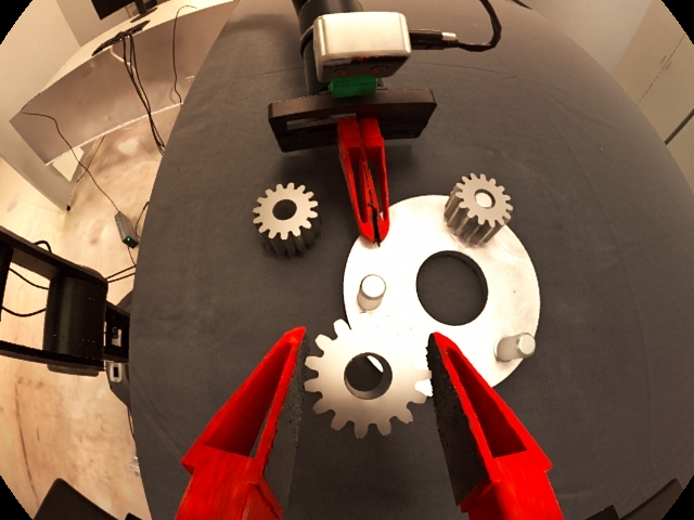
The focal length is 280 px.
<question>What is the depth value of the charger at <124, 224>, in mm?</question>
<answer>Approximately 1158 mm.</answer>
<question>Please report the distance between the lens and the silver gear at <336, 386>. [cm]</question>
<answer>I'd say 8.3 cm.</answer>
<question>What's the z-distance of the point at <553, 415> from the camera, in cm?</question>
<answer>Estimated at 14.0 cm.</answer>
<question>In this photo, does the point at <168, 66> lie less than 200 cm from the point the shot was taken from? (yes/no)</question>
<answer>yes</answer>
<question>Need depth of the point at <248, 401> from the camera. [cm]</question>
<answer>The point at <248, 401> sits about 6.5 cm away.</answer>
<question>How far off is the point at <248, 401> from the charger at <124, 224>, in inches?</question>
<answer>My estimate is 63.2 in.</answer>
